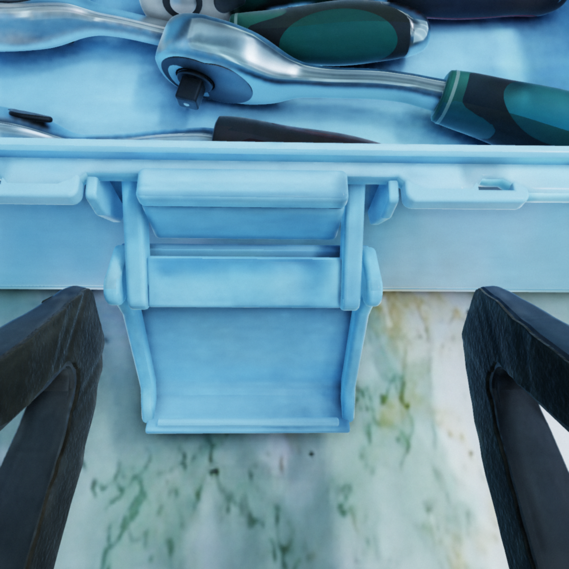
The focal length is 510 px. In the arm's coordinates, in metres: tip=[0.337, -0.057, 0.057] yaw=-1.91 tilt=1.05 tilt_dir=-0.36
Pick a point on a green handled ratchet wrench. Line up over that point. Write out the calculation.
Green handled ratchet wrench: at (525, 113)
Going straight down, the gripper lands at: (279, 350)
Gap right in the image ≈ 0.071 m
Gap up in the image ≈ 0.073 m
Image right, in the arm's axes = (cos(yaw), sin(yaw)) = (cos(-1.91), sin(-1.91)) = (-0.333, -0.943)
Image up, in the arm's axes = (-sin(yaw), cos(yaw)) = (0.943, -0.333)
Move = gap right × image right + gap up × image up = 0.071 × (-0.333, -0.943) + 0.073 × (0.943, -0.333) = (0.045, -0.091) m
New position = tip + move = (0.337, -0.057) + (0.045, -0.091) = (0.382, -0.148) m
Length of the move = √(0.045² + (-0.091)²) = 0.102 m
Already lined up (within 0.02 m)? 0.102 ≥ 0.02, so no
